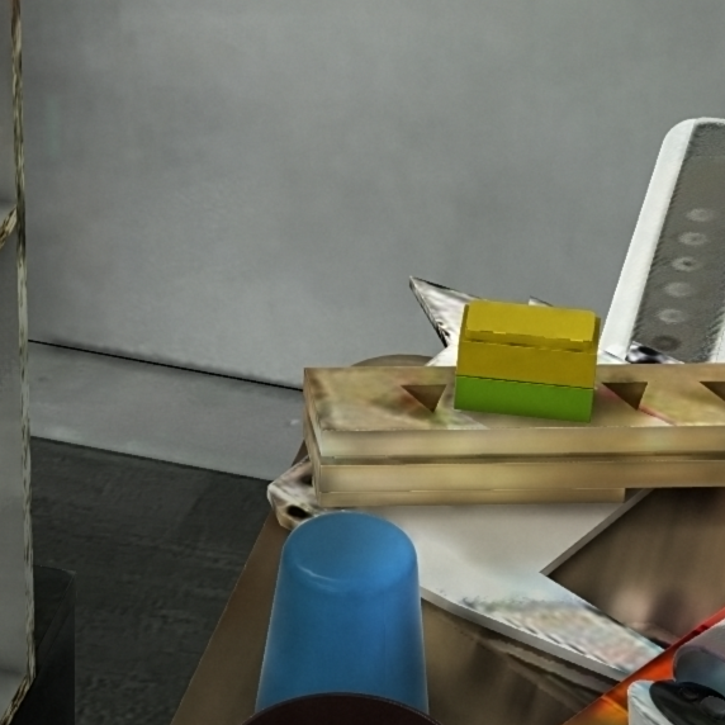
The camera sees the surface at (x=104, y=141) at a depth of 8.7ft.
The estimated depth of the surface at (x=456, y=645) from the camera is 4.3ft.
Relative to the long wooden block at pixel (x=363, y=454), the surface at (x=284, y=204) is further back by 4.2ft.
